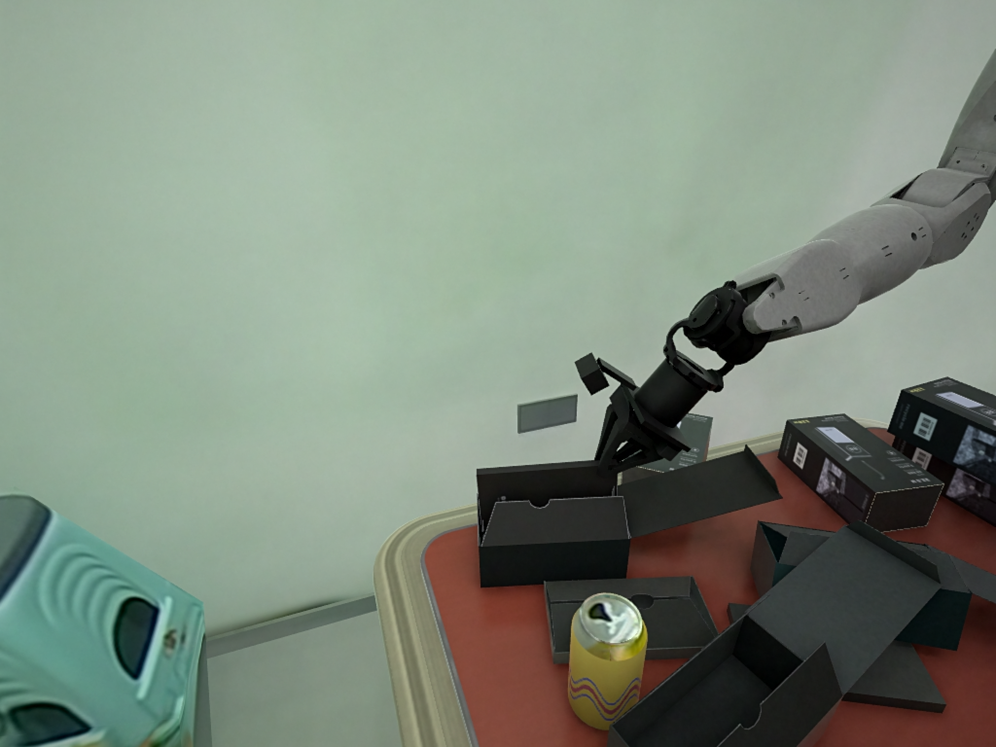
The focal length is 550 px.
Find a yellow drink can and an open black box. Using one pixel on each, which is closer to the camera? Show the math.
Yellow drink can: at (615, 623), depth ≈ 48.1 cm
Open black box: at (732, 676), depth ≈ 53.5 cm
Comparison: 48.1 < 53.5
Answer: yellow drink can
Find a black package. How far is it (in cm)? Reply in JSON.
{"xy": [880, 481], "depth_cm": 70.8}
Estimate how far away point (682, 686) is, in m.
0.50
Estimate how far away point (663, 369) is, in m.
0.60
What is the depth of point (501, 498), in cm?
66.2
